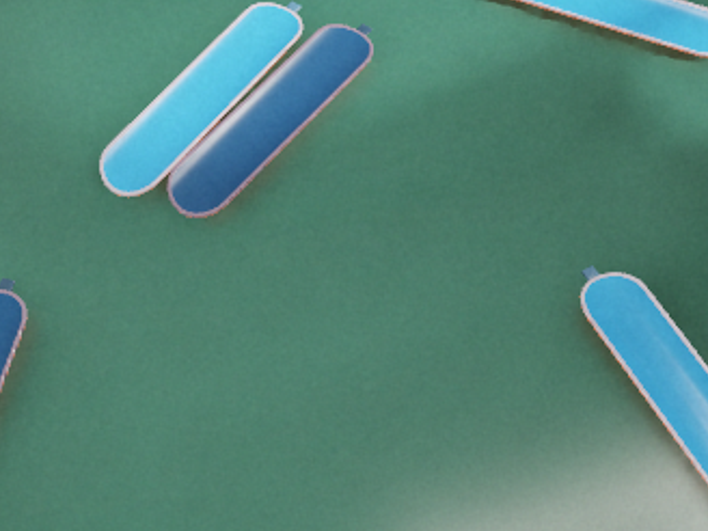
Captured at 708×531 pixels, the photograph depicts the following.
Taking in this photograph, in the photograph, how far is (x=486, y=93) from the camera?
0.646 ft

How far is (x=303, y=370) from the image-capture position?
0.163 metres

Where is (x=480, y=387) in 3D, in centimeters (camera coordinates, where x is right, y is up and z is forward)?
(2.4, -2.4, 16.4)

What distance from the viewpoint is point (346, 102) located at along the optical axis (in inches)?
7.62

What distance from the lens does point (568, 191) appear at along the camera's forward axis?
0.610 ft

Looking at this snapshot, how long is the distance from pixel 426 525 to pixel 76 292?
82mm

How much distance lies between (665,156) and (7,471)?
151mm

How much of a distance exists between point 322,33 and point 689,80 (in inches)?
3.34

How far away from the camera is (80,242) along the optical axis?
0.173 meters

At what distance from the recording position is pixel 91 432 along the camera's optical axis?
155 millimetres

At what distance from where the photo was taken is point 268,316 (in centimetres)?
16.8

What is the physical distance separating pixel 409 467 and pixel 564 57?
4.13 inches

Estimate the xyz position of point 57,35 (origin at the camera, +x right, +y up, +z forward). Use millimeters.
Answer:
(-68, 53, 198)

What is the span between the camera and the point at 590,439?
6.31 inches

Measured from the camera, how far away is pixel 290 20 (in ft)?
0.663

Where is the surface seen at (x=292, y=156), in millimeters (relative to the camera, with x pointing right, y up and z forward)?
(-14, 23, 186)
